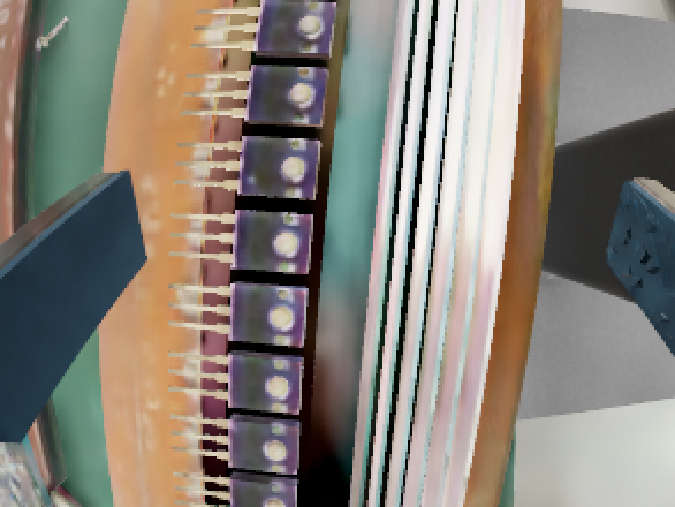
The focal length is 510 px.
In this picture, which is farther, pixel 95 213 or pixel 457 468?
pixel 457 468

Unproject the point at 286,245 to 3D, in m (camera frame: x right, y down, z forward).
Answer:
(-0.013, -0.002, 0.134)

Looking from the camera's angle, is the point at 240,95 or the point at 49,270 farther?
the point at 240,95

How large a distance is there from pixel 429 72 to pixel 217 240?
3.01 inches

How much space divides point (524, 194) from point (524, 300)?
31 mm

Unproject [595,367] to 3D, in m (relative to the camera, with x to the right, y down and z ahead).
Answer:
(0.358, 0.152, 0.628)

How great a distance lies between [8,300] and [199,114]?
0.092 m

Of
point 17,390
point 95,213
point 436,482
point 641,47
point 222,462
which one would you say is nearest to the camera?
point 17,390

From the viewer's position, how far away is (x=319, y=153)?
0.452ft

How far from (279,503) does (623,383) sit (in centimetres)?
65.4

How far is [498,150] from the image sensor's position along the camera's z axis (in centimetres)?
12.5

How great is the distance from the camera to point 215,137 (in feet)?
0.464

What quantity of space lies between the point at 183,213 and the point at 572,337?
0.616 meters

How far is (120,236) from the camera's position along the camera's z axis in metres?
0.091

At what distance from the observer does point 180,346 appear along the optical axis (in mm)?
147

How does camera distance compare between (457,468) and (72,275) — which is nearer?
(72,275)

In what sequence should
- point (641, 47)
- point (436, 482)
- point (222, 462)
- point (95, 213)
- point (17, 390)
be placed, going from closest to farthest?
point (17, 390) < point (95, 213) < point (436, 482) < point (222, 462) < point (641, 47)

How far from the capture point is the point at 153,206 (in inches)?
5.67

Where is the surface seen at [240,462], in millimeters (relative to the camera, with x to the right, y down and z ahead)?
(-30, 62, 143)

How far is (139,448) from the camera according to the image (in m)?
0.150

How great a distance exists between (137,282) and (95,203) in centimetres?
6.9

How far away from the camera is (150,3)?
0.140m

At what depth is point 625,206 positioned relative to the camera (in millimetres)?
86
